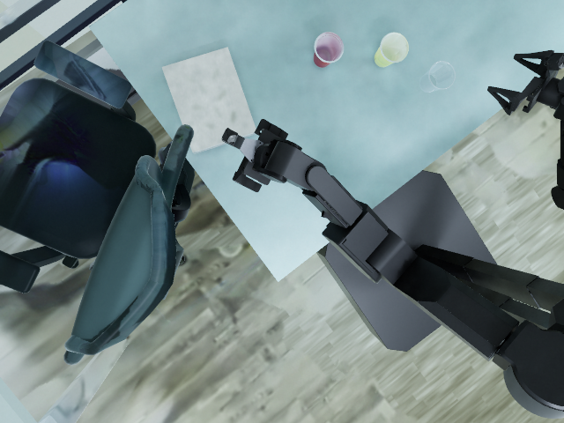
From the viewpoint of this shot, is the clear plastic cup seen at (432,78) under 40 cm away? Write 1 for yes and 0 for no.
Answer:
0
Can you tell me which is farther away, the red cup seen at (329,55) or the office chair seen at (82,175)?
Answer:
office chair
Determine the additional camera distance of the spot at pixel (31,185) over the spot at pixel (543,77). Give it in cm. Just the number.
Answer:
33.4
Range to the yellow cup seen at (389,53)? Give it in cm. Just the number.
Answer:
103.6
is the spot at pixel (114,162) more distant from the lens than the spot at pixel (515,304)
Write 1 for yes and 0 for no.
Answer:
1
What's the camera depth reading for the spot at pixel (315,63)? Give it in cm. Just the number.
Answer:
100.6
What's the depth to the spot at pixel (207,121)? Give it in cm. Just the number.
Answer:
94.9
